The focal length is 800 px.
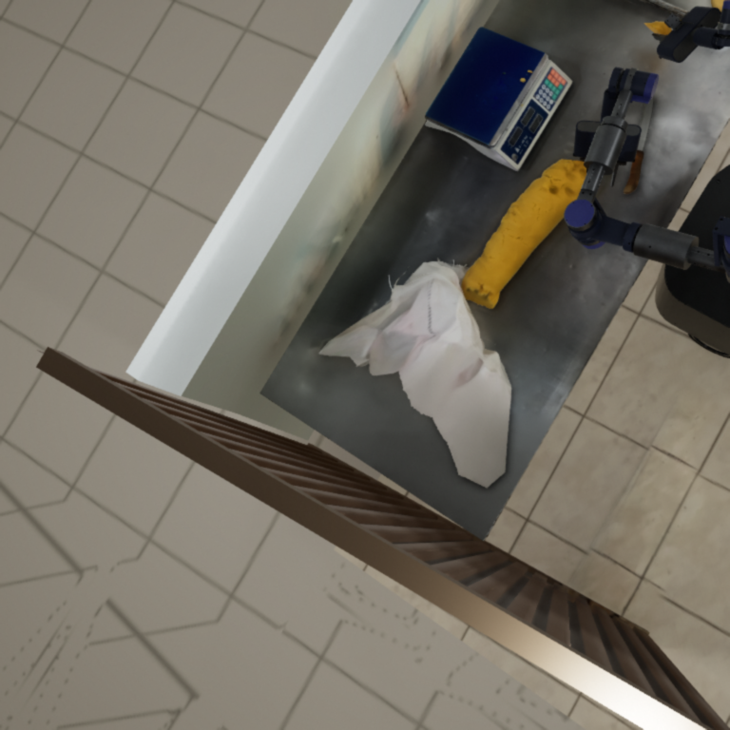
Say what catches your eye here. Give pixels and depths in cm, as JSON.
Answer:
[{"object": "digital scale", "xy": [547, 86], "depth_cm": 235.5}, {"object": "scale weighing pan", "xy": [463, 109], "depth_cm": 234.9}, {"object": "long yellow dough roll", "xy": [478, 289], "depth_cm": 229.3}, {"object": "crumpled white cloth", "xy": [468, 410], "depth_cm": 221.1}]

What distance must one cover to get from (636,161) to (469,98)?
514 mm

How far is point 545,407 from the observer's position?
2231 mm

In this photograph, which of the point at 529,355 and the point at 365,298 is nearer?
the point at 529,355

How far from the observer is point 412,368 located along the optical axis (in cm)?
224.7

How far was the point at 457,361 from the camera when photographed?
221.7cm

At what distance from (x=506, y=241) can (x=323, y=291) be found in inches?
22.43

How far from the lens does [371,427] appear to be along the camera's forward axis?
7.665ft

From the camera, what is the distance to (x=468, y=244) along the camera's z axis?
238.1cm

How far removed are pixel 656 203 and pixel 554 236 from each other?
0.961ft

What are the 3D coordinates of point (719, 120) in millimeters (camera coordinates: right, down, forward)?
(1006, -696, 2280)

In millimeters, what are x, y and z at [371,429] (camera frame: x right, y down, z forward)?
(18, 187, 2335)

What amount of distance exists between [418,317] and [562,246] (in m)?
0.469

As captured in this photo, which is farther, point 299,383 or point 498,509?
point 299,383

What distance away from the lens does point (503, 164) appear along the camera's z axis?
240.6cm

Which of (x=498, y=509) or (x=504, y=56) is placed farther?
(x=504, y=56)

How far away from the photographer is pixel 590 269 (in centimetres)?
227.9

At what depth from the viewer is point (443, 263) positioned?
7.736 ft
